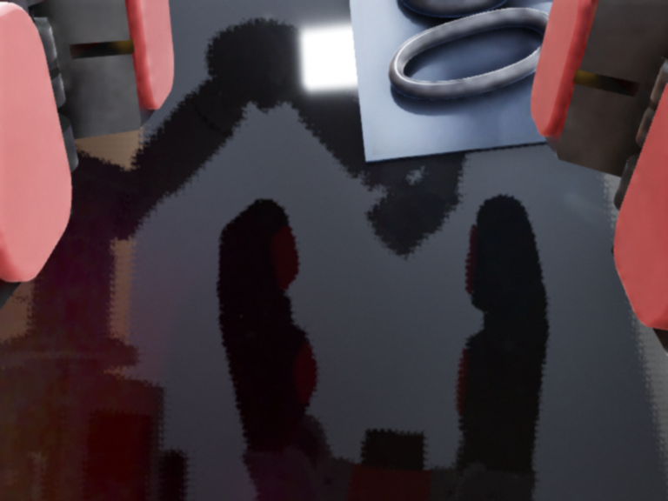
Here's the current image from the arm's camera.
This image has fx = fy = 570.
Pixel (484, 440) and pixel (485, 97): which one is nearer to the camera? Tell me briefly.
I'd say pixel (484, 440).
the depth at pixel (98, 74)? A rough figure will do. Tell me briefly.
Depth: 5 in.
Any idea how far pixel (118, 176) is from pixel (420, 347)? A rough figure will do. Tell me briefly.
Looks like 5 in.
What's the z-distance of pixel (118, 176) from the camera? A rough figure will do. Tell me briefly.
9 in, roughly.
Looking at this photo, what's the depth of pixel (224, 63)? A rough figure will do. Tell me briefly.
Somewhere near 10 in.
Camera-to-pixel (420, 347) range? A rough figure will do. Tell me briefly.
I'd say 8 in.
Could you estimate how far pixel (518, 433) is from the camera? A rough figure will do. Tell me briefly.
Maybe 7 in.
Checking: how far is pixel (98, 74) from pixel (484, 440)? A rough figure will do. Tell me briefly.
My estimate is 6 in.
